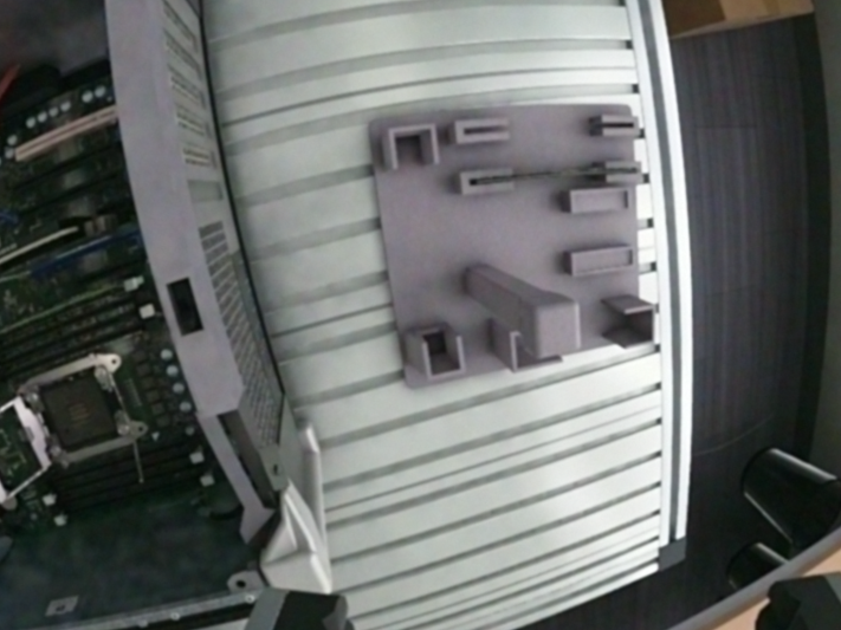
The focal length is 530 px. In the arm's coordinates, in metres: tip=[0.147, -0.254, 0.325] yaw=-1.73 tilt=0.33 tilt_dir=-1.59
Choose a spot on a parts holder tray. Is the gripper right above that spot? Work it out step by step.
Parts holder tray: pixel (444, 232)
Going straight down, the gripper lands at: (368, 282)
Offset right in the image: about 0.057 m
Offset up in the image: about 0.036 m
Image right, in the arm's axes = (cos(yaw), sin(yaw)) = (cos(-1.73), sin(-1.73)) = (-0.159, -0.987)
Image up, in the arm's axes = (-sin(yaw), cos(yaw)) = (0.987, -0.159)
Move = offset right * image right + offset up * image up = 0.057 * (-0.159, -0.987) + 0.036 * (0.987, -0.159) = (0.026, -0.062) m
Target = tip + move = (0.147, -0.254) + (0.026, -0.062) = (0.173, -0.316) m
Length of the move = sqrt(0.026^2 + (-0.062)^2) = 0.067 m
Lined up (within 0.02 m)? 0.067 >= 0.02, so no
